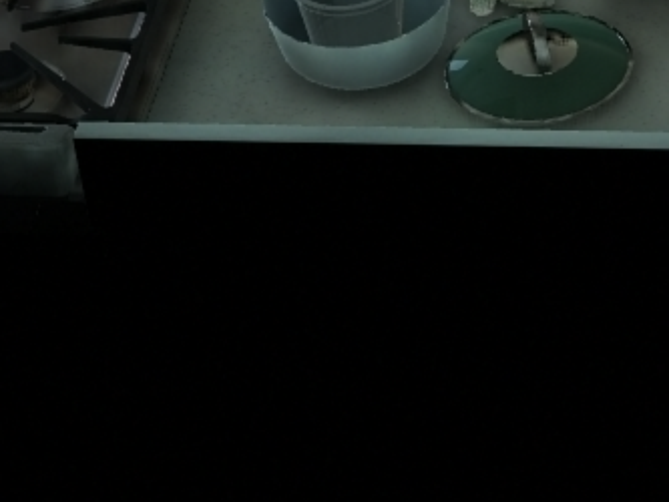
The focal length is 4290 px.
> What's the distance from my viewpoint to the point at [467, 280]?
~3.82 m.
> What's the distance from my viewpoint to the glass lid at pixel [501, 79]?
~3.92 m.
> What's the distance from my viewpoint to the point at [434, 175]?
~3.74 m.
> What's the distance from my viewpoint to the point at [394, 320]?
~3.87 m.
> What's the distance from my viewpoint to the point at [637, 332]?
~3.82 m.
